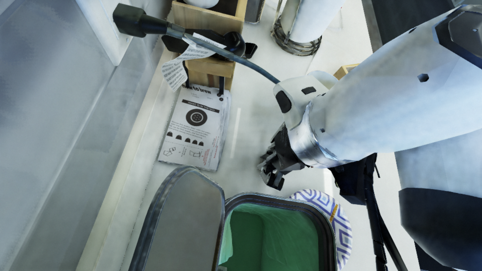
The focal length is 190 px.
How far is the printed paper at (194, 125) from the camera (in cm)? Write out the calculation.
Real size ≈ 12.9 cm
Edge pixels: (170, 121), (227, 132)
Apparent size = √((227 − 170)² + (132 − 121)²) = 58 px
Distance from the camera = focal length × real size / apparent size = 190 × 12.9 / 58 = 42.3 cm
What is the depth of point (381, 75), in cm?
13.5
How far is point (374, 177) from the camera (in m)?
0.468
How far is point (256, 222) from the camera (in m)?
0.371
